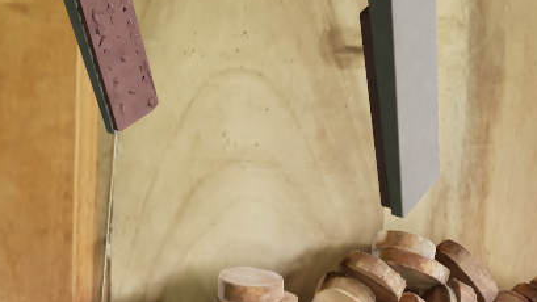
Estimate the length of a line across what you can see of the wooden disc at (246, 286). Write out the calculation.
Real size ≈ 6.0 cm
Opposite edges: (218, 286), (283, 286)
Size in pixels = 283 - 218 = 65 px
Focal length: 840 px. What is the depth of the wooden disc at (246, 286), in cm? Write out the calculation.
Distance = focal length × real size / size in pixels = 840 × 6.0 / 65 = 77.5 cm
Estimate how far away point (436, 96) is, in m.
0.207
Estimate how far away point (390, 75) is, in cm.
18.7
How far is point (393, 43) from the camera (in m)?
0.182
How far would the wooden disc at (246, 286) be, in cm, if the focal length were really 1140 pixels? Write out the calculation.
Distance = focal length × real size / size in pixels = 1140 × 6.0 / 65 = 105.2 cm
